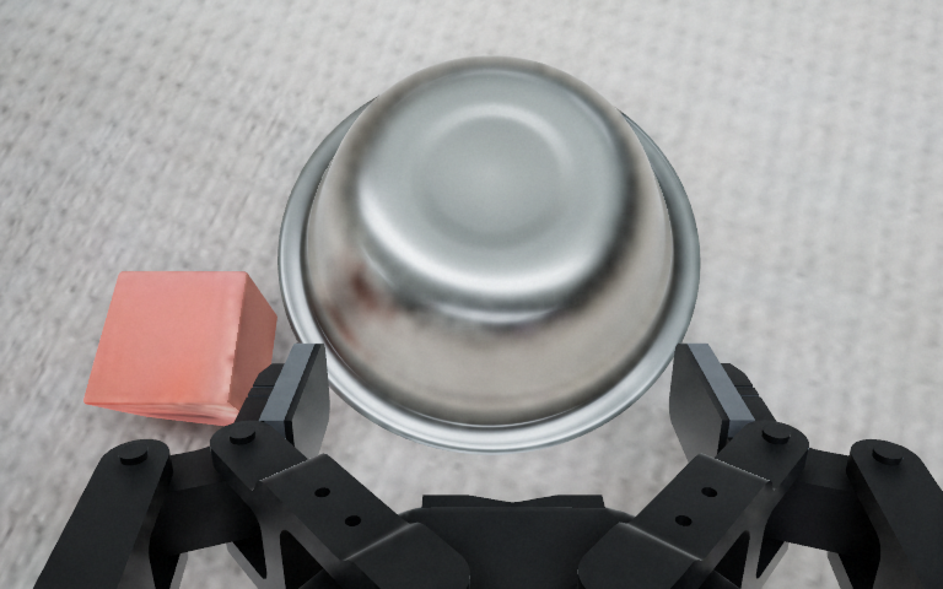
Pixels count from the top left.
What is the forward (approach-axis) distance from the jaw tips to the surface at (710, 203)? Report lengths in cm. Roughly is fine. Reply in plain English.

Along the tool axis, the surface at (710, 203) sits beyond the tool tip by 7 cm.

How far is the surface at (77, 258) in front of your fingers, counting only the gripper's forward direction? Report lengths in cm. Roughly is fine. Reply in plain English.

The along-axis distance from the fingertips to the surface at (77, 258) works out to 6 cm.

Are the gripper and the surface at (521, 96) aligned to within 4 cm? Yes or no?

No.

